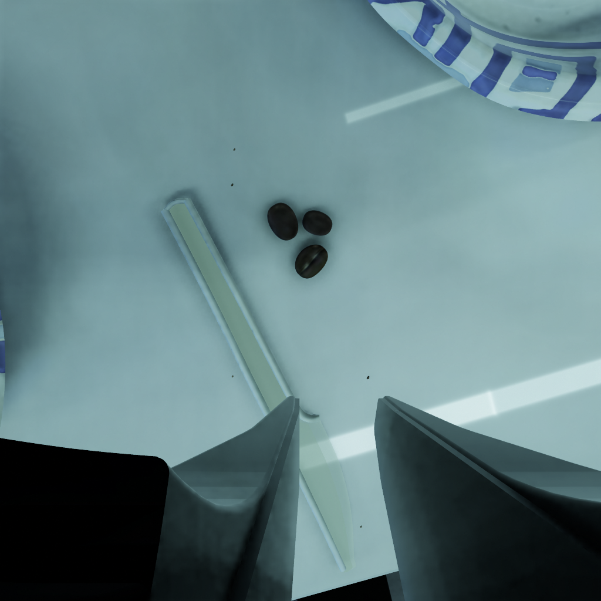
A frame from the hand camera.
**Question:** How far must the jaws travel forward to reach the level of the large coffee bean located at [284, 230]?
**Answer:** I'd say 6.5 centimetres.

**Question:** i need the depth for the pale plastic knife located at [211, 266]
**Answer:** It's 16.5 centimetres away.

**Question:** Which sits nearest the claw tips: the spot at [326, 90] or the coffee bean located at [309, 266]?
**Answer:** The coffee bean located at [309, 266] is closer.

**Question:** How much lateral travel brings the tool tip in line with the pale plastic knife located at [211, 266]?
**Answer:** I'd say 3.7 centimetres to the left.

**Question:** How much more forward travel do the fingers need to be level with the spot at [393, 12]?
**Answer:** 6.0 centimetres more.

